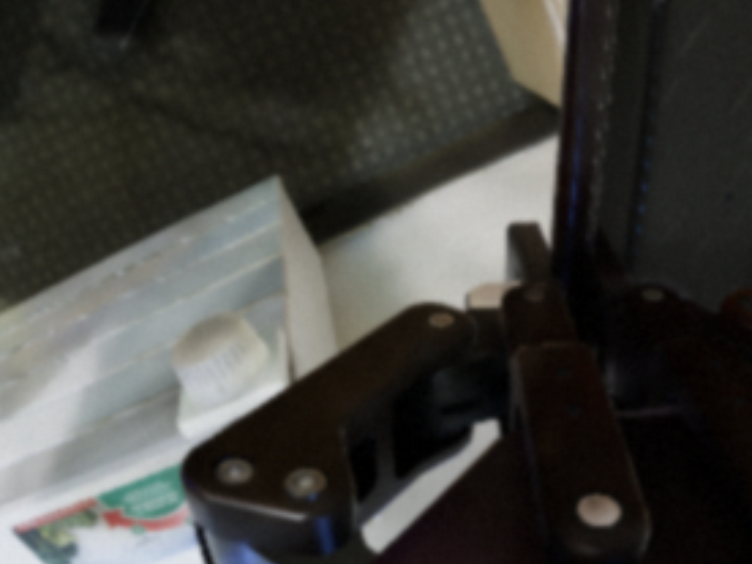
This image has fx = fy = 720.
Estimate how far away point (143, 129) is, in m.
0.947
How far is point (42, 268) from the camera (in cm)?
98.6
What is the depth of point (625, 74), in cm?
17.3
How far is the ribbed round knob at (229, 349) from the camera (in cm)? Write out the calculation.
Physical size ≈ 5.8 cm
Edge pixels: (182, 381), (256, 332)
Size in pixels = √((256 - 182)² + (381 - 332)²) = 89 px
Distance from the camera = focal length × physical size / size in pixels = 720 × 5.8 / 89 = 46.9 cm
